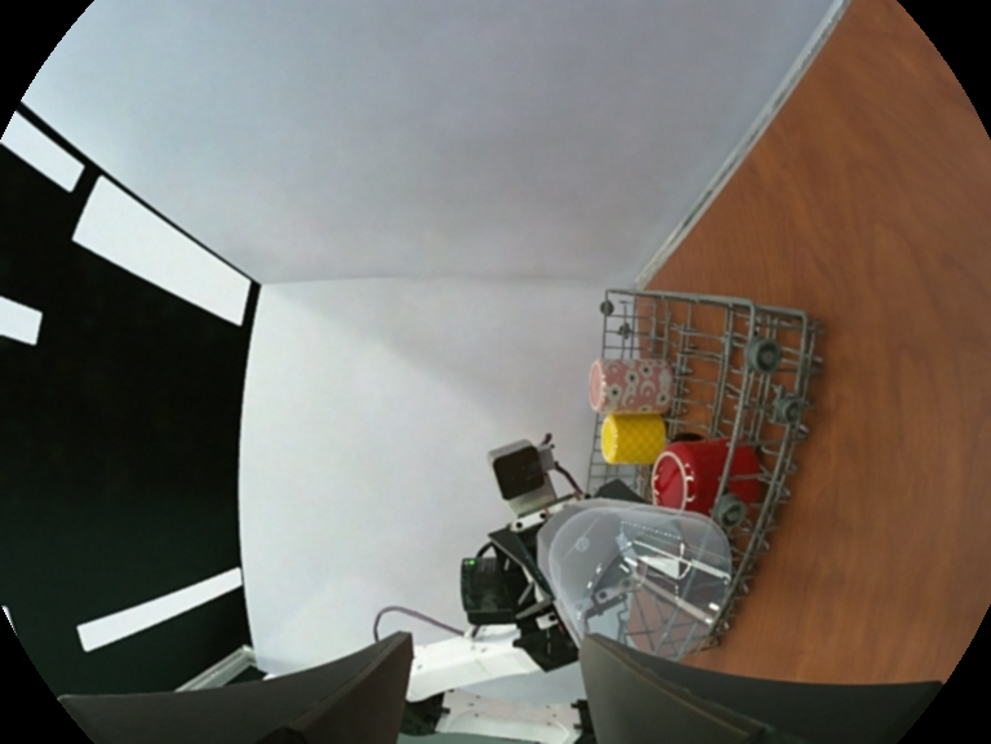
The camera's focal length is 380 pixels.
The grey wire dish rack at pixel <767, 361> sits 22 cm from the gripper's fingertips.
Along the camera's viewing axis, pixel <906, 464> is 13 cm out.
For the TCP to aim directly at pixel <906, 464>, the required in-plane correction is 26 cm right and 1 cm up.
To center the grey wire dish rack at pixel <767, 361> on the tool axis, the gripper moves 18 cm right and 6 cm up.
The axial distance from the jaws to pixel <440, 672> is 17 cm.
